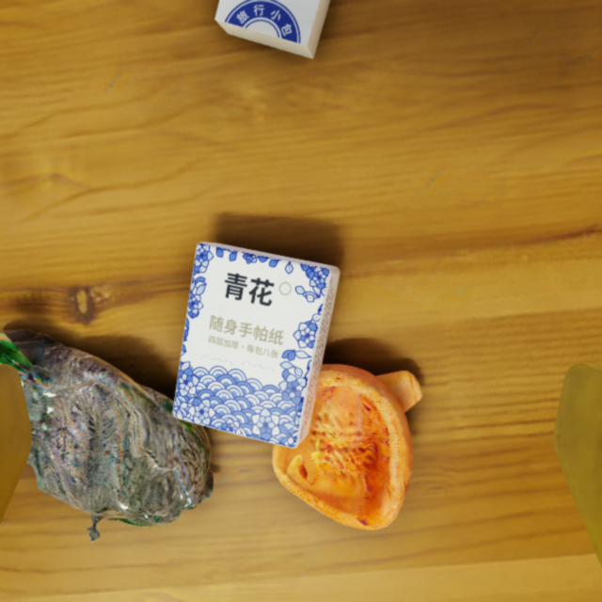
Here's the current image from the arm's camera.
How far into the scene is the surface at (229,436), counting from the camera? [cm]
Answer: 21.1
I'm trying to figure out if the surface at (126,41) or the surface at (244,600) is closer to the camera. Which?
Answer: surface at (126,41)
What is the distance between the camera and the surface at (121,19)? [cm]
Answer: 18.7
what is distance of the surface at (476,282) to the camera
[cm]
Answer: 19.7
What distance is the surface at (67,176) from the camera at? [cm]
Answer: 19.7
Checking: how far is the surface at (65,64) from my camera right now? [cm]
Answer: 19.0
